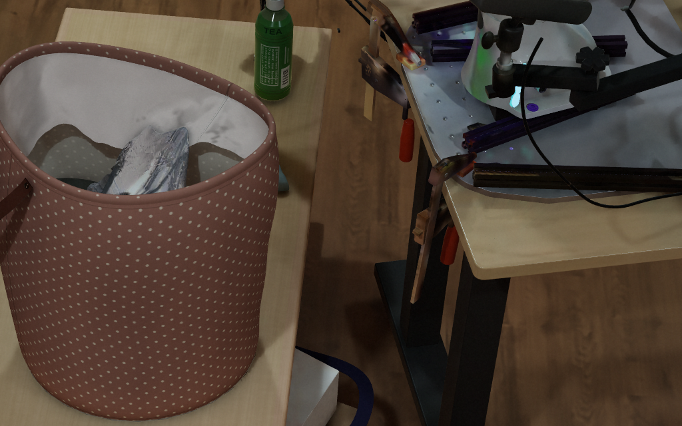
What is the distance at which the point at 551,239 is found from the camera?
2386 millimetres

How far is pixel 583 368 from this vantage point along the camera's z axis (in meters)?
3.20

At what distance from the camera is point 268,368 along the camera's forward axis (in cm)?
256.3

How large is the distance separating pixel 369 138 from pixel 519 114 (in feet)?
3.81

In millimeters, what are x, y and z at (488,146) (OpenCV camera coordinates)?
(213, -96, 2497)

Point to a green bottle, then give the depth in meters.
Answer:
[270, 73], 2.967 meters

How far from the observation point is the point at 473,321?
266.2cm

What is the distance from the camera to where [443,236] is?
9.573 ft

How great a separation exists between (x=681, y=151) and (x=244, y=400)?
2.406ft

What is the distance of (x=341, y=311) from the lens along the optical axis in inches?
128.95

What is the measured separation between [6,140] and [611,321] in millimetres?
1461

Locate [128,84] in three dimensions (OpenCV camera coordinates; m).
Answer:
(-0.299, -0.182, 2.433)

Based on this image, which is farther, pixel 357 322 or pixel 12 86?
pixel 357 322

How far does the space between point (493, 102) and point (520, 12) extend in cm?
59.7

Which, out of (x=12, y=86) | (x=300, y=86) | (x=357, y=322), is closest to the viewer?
(x=12, y=86)

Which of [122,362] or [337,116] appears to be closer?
[122,362]

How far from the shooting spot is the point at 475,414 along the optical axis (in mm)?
2822

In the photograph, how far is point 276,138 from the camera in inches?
89.35
